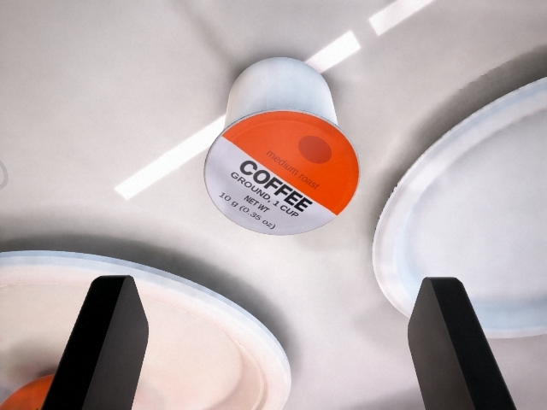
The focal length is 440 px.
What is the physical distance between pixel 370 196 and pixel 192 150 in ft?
0.257

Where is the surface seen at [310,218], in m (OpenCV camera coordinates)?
(0.012, 0.004, 0.137)

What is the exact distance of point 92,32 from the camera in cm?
14.5

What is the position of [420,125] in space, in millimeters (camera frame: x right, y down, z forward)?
(56, -30, 168)

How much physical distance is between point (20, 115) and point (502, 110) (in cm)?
17.4

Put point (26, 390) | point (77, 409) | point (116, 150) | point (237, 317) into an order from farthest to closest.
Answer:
1. point (26, 390)
2. point (237, 317)
3. point (116, 150)
4. point (77, 409)

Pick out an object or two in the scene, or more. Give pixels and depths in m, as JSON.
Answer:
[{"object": "plate", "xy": [67, 254], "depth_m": 0.189}, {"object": "coffee pod", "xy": [290, 169], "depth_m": 0.124}]

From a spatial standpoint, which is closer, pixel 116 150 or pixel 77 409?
pixel 77 409

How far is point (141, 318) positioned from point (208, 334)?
0.165 m

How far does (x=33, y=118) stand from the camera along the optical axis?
0.165 metres

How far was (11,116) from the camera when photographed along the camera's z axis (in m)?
0.164

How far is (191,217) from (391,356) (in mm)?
162

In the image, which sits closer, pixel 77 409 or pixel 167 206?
pixel 77 409

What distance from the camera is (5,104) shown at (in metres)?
0.161

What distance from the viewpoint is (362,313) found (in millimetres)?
245

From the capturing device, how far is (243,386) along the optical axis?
28.1cm

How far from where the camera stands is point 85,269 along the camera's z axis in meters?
0.186

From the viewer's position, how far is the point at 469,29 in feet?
0.473
